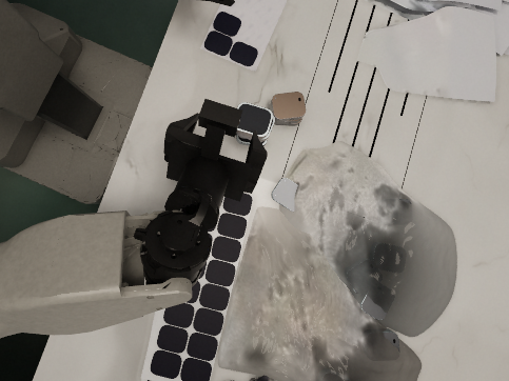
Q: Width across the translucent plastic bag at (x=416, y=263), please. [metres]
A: About 0.20 m.
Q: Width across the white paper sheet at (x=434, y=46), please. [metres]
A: About 0.15 m.
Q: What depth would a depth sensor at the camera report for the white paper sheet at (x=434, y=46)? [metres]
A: About 0.69 m.
